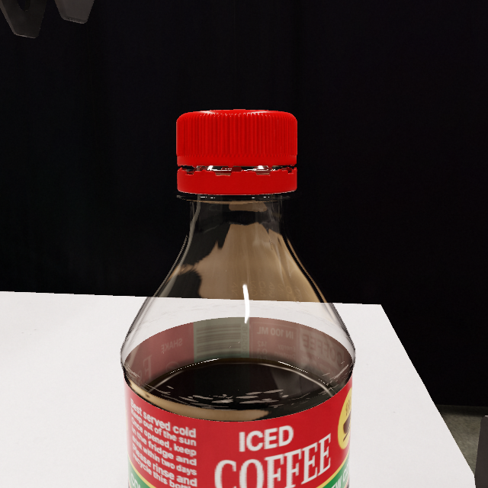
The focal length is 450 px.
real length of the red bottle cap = 28 mm
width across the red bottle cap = 12 mm
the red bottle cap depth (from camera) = 99 mm
